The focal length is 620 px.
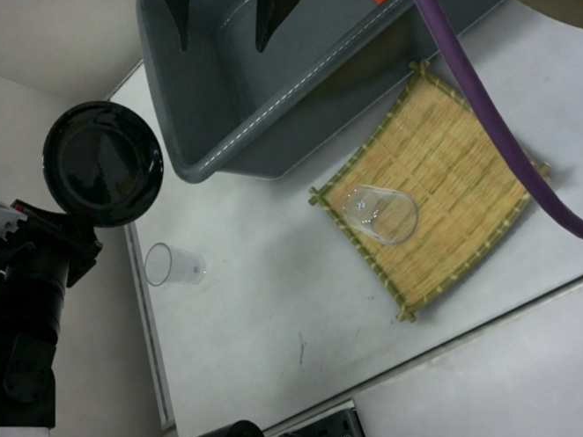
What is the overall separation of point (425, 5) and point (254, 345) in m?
0.703

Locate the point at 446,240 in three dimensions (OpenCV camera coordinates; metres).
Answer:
(0.170, 0.024, 0.681)

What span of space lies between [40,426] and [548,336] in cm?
46.2

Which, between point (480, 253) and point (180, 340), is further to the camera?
point (180, 340)

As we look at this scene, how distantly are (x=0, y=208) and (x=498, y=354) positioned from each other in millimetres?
503

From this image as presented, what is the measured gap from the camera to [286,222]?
0.855m

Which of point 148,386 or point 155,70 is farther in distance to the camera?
point 148,386

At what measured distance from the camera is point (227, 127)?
2.949 ft

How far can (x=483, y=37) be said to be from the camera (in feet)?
2.305

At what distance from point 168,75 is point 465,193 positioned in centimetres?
45.1

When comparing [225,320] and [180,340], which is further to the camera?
[180,340]

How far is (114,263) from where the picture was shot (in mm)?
1109

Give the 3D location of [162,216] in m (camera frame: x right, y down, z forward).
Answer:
(-0.217, -0.003, 1.045)

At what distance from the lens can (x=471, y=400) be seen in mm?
629

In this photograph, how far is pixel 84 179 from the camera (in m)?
0.743

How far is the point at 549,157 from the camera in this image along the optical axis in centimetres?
62.9

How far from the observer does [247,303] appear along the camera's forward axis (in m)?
0.877
